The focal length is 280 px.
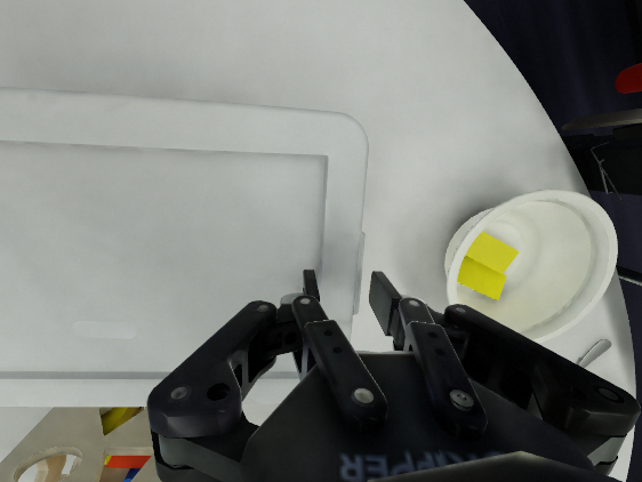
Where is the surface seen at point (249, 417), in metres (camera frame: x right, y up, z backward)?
(-0.095, -0.228, -0.358)

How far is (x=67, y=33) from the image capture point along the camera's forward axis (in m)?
0.218

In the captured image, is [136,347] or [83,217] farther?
[136,347]

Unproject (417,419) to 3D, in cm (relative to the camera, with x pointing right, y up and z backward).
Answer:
(2.4, -4.6, -7.3)

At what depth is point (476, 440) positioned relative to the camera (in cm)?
6.9

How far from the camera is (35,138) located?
0.135 m

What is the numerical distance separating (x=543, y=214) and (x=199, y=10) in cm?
36.8

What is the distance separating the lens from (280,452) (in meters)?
0.062

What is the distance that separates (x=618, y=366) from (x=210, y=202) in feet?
1.784

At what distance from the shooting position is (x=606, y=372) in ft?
1.283

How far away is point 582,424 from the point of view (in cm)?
8.0

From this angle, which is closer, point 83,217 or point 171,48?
point 83,217

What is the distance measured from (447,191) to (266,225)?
8.30 inches

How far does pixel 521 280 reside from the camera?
326mm

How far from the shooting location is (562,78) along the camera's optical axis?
997 millimetres

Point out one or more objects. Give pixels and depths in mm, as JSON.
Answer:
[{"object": "silver spoon", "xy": [591, 356], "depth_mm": 376}, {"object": "yellow block", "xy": [482, 249], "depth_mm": 301}]

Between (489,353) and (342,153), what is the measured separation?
0.117m

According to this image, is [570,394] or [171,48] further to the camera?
[171,48]
